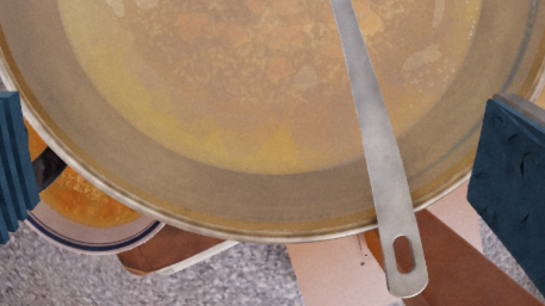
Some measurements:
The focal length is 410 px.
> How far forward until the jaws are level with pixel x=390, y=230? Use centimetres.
9.3 centimeters
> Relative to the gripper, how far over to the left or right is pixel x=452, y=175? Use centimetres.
Right: 10.8 centimeters
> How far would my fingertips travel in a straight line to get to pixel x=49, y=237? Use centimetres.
36.7 centimeters
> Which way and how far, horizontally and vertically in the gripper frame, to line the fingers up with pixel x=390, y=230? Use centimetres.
Right: 7.0 centimeters, down: 8.7 centimeters
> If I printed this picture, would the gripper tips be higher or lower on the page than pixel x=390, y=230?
Higher
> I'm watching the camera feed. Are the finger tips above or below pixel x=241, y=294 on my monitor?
Above
